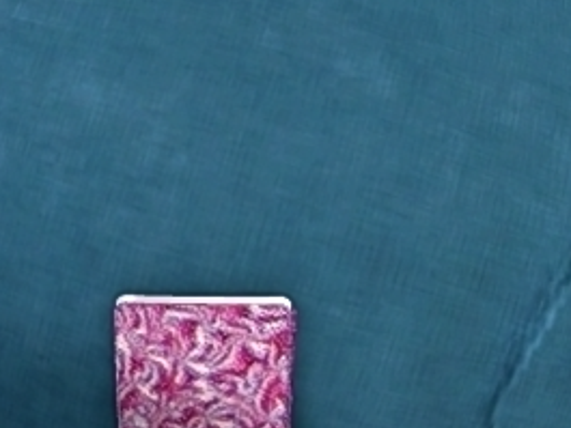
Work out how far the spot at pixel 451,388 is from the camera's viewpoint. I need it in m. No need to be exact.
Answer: I'd say 0.18 meters.
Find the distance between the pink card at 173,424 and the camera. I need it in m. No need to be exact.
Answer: It's 0.17 meters away.
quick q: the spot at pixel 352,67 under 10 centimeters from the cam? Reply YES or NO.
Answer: NO
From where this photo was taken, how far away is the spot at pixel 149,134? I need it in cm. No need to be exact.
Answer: Approximately 18 centimeters.
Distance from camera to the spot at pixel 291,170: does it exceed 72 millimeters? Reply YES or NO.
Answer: YES
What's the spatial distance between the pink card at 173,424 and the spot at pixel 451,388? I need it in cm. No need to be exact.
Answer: I get 10 centimeters.
